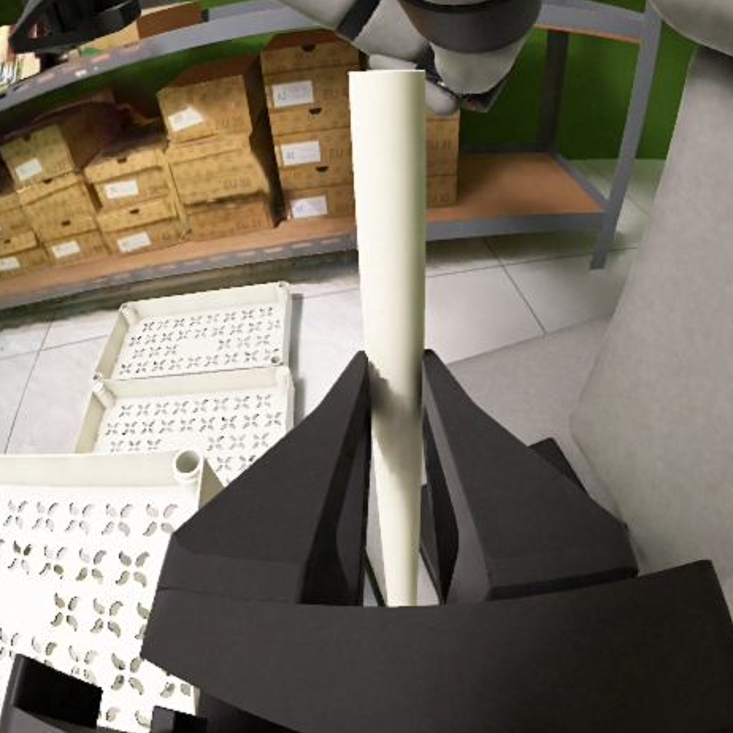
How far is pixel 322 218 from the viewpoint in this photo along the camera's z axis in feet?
2.60

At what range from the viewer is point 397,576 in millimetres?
177

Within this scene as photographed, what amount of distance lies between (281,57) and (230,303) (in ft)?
1.47

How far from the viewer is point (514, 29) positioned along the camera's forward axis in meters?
0.19

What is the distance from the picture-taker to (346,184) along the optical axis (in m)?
0.75

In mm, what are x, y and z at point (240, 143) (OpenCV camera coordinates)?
(-209, -353, 638)

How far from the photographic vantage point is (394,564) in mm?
170

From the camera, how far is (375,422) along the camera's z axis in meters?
0.12

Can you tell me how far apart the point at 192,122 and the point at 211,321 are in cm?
35.8

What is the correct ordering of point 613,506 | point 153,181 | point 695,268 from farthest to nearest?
point 153,181 → point 613,506 → point 695,268

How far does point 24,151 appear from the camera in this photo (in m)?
0.59

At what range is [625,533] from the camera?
0.05m

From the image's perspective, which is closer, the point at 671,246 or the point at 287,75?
the point at 671,246

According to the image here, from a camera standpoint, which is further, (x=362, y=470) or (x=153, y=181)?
(x=153, y=181)

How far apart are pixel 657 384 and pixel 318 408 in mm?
196

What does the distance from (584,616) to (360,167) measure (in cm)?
8.2

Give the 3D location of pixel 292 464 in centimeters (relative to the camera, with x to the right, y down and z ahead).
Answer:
(-1.1, 1.5, 6.7)

